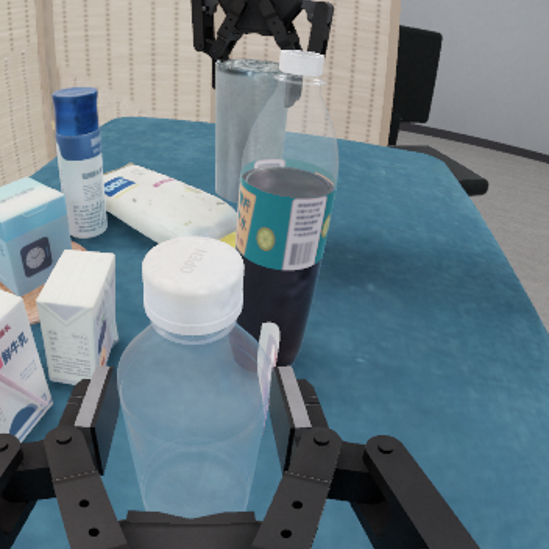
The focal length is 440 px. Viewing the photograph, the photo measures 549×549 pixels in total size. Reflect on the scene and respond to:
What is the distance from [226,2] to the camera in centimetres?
35.5

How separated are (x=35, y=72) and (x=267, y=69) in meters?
0.94

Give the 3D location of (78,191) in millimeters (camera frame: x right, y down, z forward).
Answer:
(-208, -88, 433)

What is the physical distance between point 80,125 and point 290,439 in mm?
385

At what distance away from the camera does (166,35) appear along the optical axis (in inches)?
39.23

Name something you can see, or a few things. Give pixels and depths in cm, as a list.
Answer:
- small white box (66,312): 26.4 cm
- light blue box (11,223): 32.7 cm

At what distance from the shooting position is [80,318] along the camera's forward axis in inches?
10.52

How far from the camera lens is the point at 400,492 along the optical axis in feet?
0.34

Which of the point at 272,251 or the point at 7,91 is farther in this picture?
the point at 7,91

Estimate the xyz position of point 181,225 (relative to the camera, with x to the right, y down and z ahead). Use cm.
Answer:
(-9.6, -5.1, 44.8)

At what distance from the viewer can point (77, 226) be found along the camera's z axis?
0.46 meters

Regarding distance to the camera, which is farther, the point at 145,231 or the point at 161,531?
the point at 145,231

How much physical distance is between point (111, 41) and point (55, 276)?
3.208ft

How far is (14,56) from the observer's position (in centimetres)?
88.7

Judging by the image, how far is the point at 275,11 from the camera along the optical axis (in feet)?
1.12

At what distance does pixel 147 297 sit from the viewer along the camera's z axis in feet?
0.44

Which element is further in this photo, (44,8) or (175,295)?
(44,8)

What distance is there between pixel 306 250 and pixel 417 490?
0.19 metres
